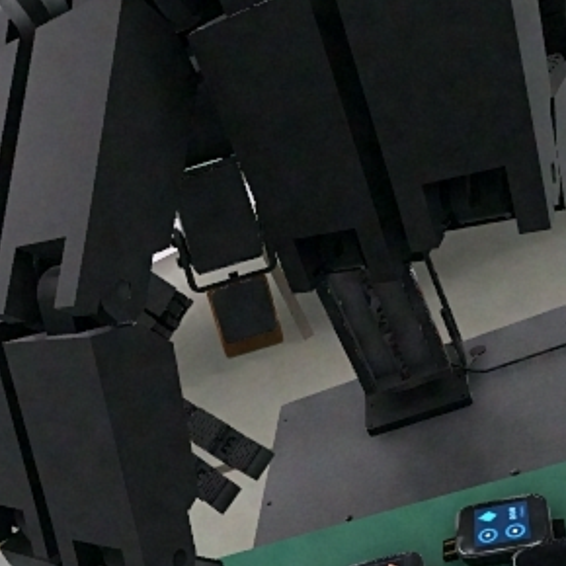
distance from camera to the spot at (x=561, y=340) in centimetres? Digits only.

110.1

Give me the range from the camera to the spot at (x=445, y=147). (Unit: centimetres) Digits only.

12.4

Tell me which of the spot at (x=2, y=188) and the spot at (x=313, y=416) sits nearer to the lens.

spot at (x=2, y=188)

